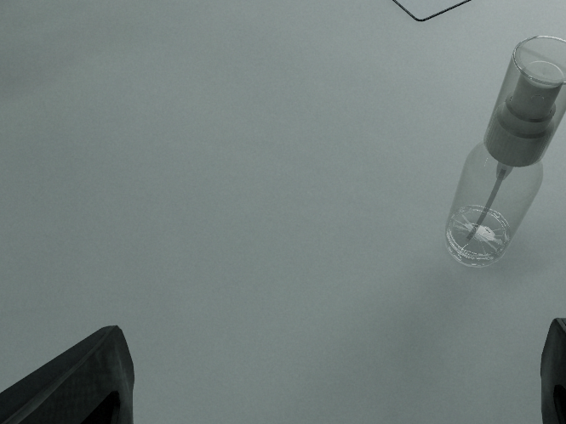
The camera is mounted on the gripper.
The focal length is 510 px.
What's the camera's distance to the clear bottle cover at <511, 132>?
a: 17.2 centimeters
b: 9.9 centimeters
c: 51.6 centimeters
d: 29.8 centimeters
a
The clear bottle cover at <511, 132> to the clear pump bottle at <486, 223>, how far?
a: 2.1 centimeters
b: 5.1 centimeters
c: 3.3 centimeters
b
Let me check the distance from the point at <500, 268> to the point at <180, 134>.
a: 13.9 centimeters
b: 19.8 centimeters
b
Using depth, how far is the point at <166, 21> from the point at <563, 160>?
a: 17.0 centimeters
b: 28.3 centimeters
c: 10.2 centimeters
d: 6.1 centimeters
b
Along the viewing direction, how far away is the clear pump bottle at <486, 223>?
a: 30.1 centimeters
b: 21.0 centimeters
b
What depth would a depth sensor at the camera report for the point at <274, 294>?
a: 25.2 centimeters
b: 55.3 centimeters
a
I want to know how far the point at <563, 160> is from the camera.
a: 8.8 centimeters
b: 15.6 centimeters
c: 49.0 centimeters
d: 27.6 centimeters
d
